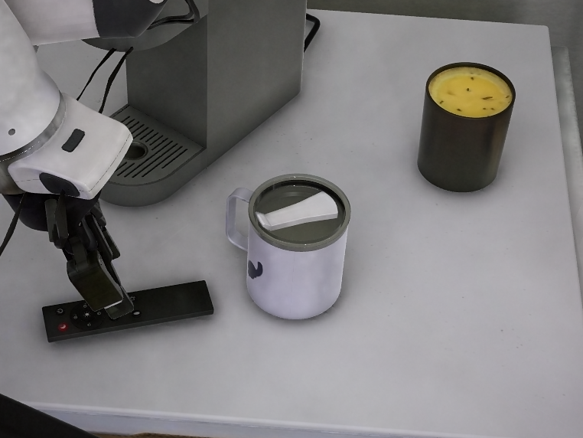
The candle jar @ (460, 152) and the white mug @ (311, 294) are 23 cm apart.
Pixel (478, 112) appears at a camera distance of 132 cm.
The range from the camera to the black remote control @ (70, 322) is 121 cm.
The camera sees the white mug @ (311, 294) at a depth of 122 cm.
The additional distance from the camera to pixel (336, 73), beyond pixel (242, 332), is 27 cm.
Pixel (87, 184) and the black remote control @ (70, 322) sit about 24 cm from each other.
